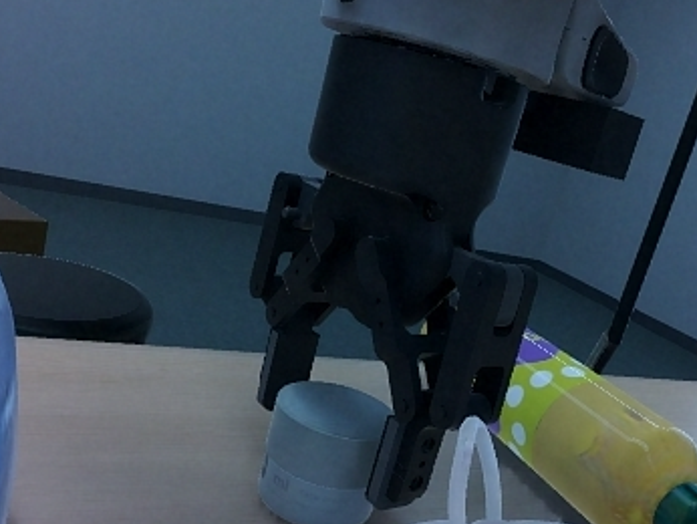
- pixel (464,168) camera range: 26.4 centimetres
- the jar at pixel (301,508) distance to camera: 30.5 centimetres
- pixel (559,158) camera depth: 30.4 centimetres
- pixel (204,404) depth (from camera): 39.7 centimetres
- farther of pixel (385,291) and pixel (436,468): pixel (436,468)
